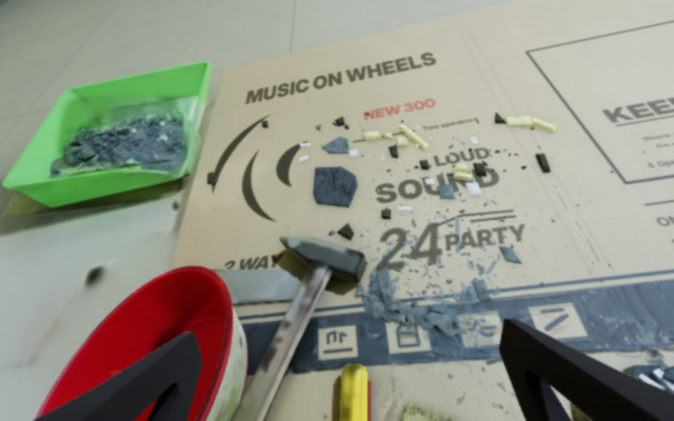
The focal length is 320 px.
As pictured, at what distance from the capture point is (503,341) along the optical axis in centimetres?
10.2

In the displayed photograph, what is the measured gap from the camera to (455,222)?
43.2 cm

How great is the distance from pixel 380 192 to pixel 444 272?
0.154 m

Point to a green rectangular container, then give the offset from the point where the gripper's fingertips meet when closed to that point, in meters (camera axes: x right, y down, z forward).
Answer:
(144, 107), offset (-0.484, -0.299, 0.697)

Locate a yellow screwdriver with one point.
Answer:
[352,403]

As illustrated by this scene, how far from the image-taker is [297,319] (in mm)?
367

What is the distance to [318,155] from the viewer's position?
0.561 meters

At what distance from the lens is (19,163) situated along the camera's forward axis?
0.658 meters

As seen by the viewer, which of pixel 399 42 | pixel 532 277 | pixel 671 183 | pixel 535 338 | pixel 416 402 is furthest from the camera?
pixel 399 42

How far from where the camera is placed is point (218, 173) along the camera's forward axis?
0.587 metres

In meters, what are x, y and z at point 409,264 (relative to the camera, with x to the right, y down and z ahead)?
(0.092, 0.069, 0.411)

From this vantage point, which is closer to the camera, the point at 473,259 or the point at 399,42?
the point at 473,259

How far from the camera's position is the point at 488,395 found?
0.316m

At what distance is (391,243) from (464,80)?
1.211ft

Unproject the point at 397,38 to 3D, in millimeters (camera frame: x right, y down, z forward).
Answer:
(138, -391, 729)

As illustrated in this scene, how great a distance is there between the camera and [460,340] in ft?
1.145

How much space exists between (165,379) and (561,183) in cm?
49.9

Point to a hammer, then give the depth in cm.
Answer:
(266, 376), 33.9 cm

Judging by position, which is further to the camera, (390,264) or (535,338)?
(390,264)

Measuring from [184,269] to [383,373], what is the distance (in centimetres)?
25.0
